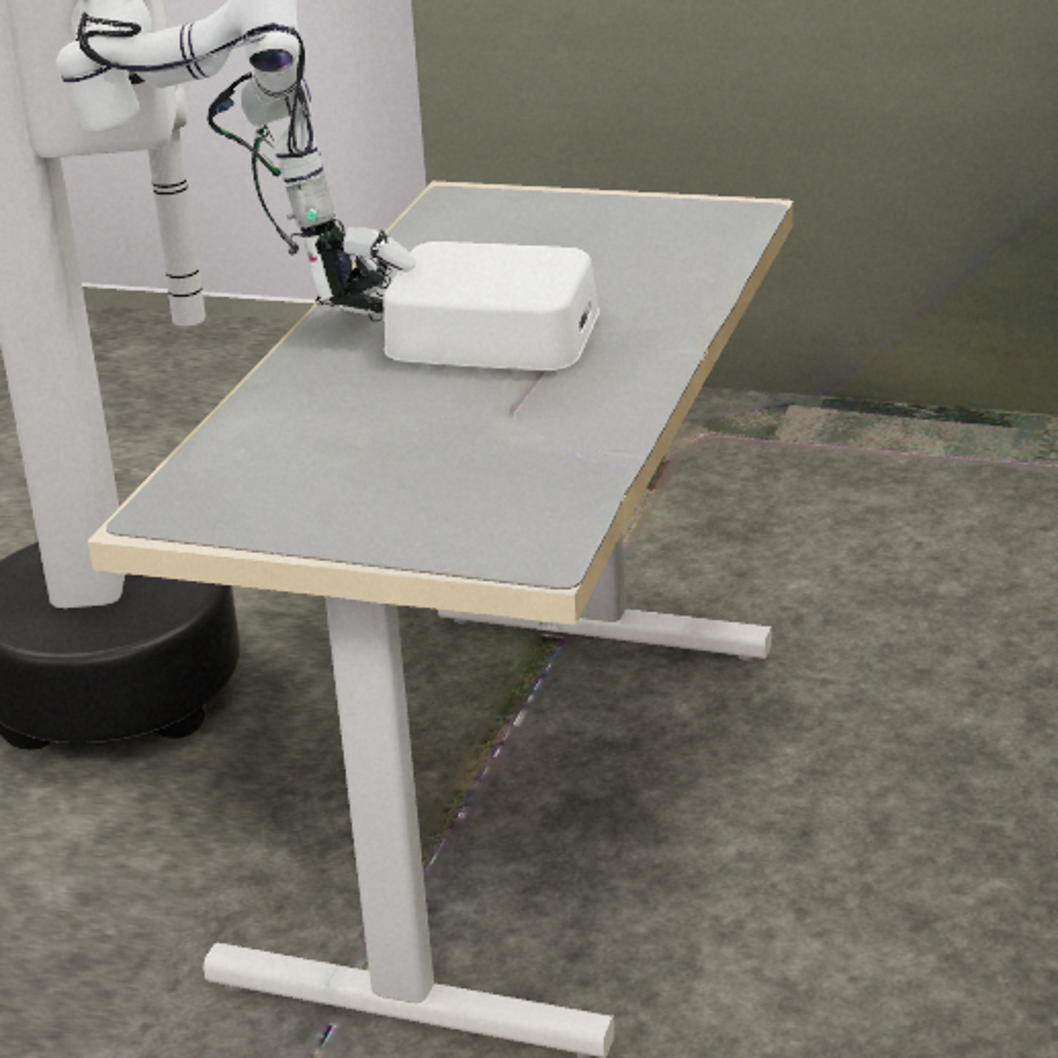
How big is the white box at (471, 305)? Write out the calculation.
Real size ~ 30.1 cm
Edges: (384, 301), (599, 311)
Apparent size = sqrt((599 - 384)**2 + (311 - 301)**2) = 215 px
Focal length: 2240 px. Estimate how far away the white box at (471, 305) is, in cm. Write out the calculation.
Distance from the camera = focal length * real size / apparent size = 2240 * 30.1 / 215 = 313.6 cm
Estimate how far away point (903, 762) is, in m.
3.481
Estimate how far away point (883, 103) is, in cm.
422.4
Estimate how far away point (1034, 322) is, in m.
4.344
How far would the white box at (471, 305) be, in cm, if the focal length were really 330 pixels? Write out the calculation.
Distance from the camera = focal length * real size / apparent size = 330 * 30.1 / 215 = 46.2 cm
